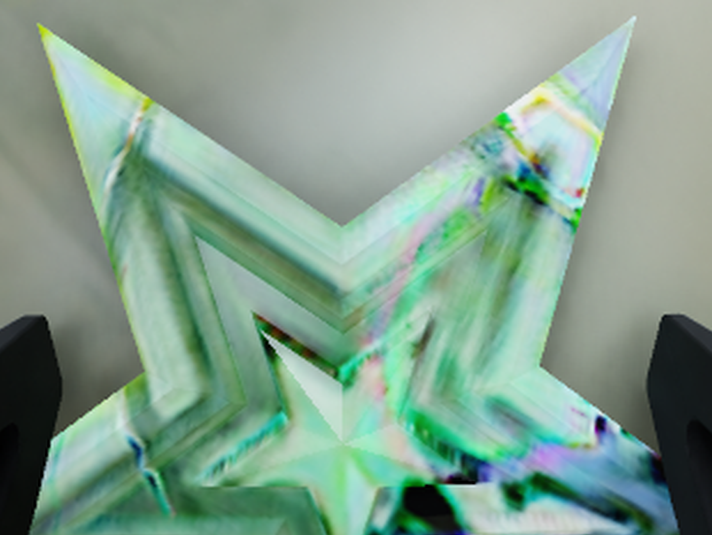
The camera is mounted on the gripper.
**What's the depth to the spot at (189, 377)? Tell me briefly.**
I'd estimate 12.3 centimetres.

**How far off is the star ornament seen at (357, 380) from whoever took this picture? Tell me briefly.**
Roughly 12.0 centimetres from the viewpoint.

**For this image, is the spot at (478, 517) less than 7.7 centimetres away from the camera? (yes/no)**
No.

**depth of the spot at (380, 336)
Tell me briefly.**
Somewhere near 12.4 centimetres.

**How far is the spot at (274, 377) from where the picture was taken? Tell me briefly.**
12.1 centimetres or so.

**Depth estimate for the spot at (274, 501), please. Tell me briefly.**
I'd say 12.5 centimetres.

